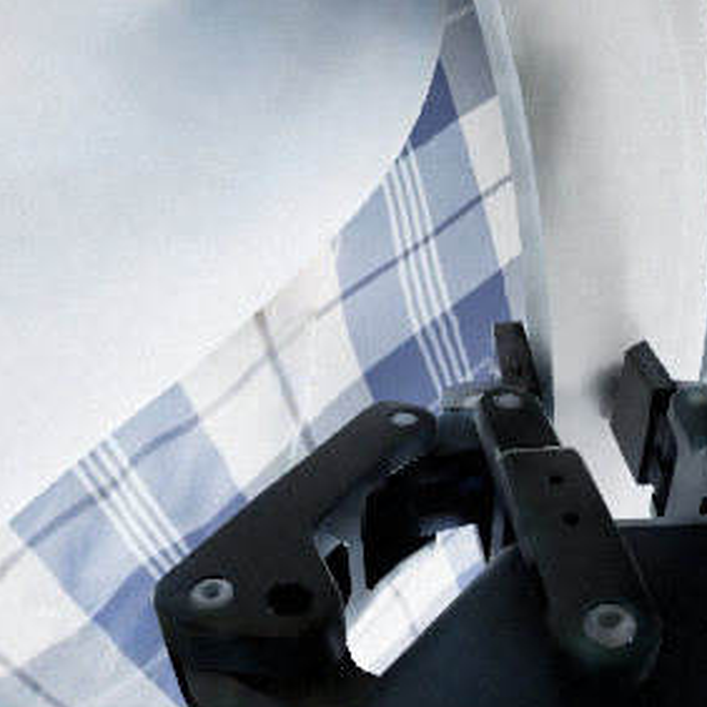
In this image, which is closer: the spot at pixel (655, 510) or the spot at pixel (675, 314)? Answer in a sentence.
In this photo, of the spot at pixel (655, 510) and the spot at pixel (675, 314), the one closer to the camera is the spot at pixel (655, 510).
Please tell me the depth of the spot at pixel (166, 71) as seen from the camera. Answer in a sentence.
The spot at pixel (166, 71) lies at roughly 28.9 cm from the camera.
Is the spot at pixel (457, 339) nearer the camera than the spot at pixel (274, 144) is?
no
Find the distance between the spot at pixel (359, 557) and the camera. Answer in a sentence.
The scene depth at the spot at pixel (359, 557) is 10.7 cm.
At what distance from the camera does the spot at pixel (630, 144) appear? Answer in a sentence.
The distance between the lens and the spot at pixel (630, 144) is 11.6 cm.
